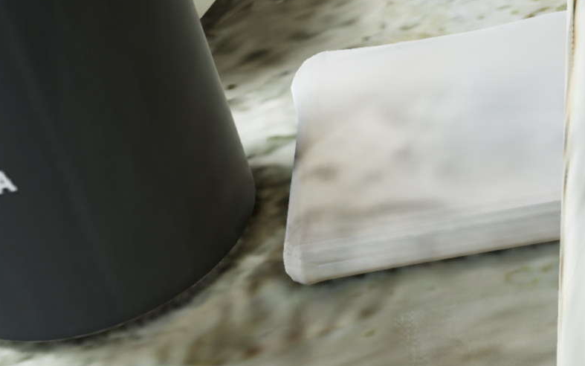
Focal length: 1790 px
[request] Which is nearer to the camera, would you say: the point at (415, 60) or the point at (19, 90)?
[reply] I'd say the point at (19, 90).
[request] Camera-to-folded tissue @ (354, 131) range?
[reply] Around 37 cm.
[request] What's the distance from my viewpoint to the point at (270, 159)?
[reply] The depth is 39 cm.
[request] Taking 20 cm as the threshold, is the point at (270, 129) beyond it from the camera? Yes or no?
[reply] Yes.
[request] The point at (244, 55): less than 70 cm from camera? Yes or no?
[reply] Yes.
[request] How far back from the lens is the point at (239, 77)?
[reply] It's roughly 42 cm from the lens.
